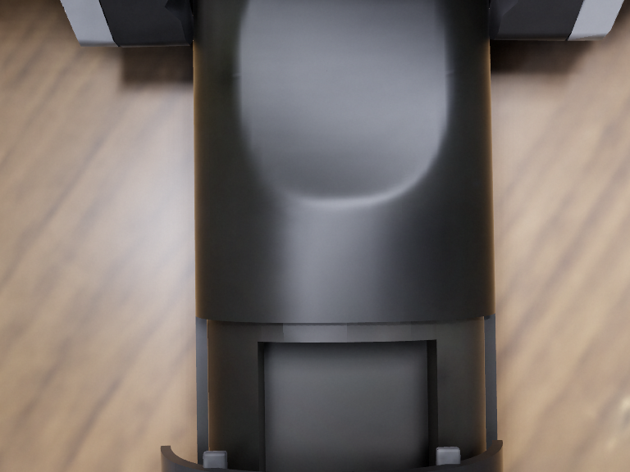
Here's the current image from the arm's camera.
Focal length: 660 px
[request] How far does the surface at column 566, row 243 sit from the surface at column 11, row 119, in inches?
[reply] approx. 3.5in
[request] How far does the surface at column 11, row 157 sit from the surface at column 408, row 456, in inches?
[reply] approx. 2.9in
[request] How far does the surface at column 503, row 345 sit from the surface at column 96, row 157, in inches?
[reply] approx. 2.7in
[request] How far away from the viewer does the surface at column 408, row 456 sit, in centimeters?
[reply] approx. 9.1cm
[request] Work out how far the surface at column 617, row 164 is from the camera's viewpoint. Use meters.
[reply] approx. 0.101m
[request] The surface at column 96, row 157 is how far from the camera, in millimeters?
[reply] approx. 102mm
